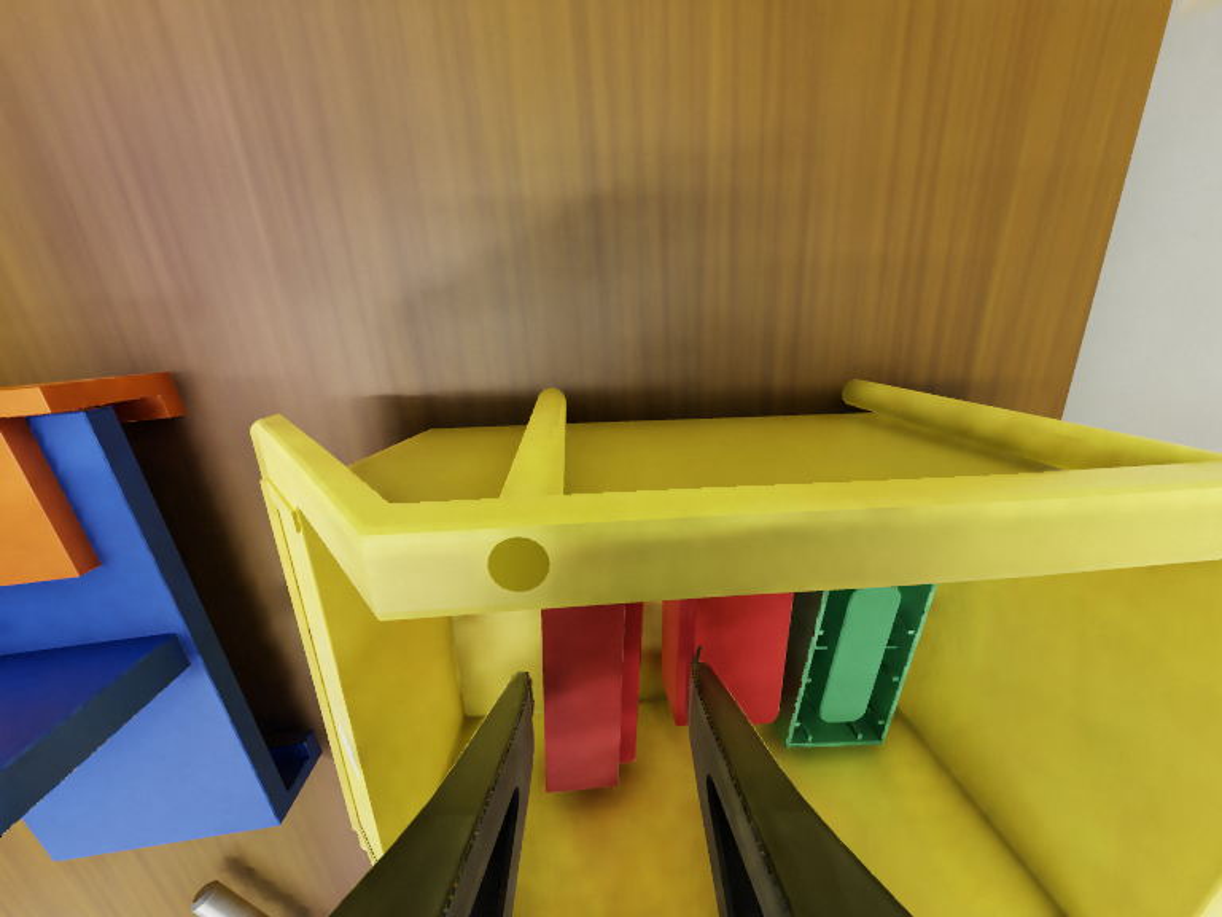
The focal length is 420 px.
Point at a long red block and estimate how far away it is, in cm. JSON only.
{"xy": [597, 653], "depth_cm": 9.7}
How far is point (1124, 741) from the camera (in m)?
0.081
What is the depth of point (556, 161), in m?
0.098
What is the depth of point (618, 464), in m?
0.079
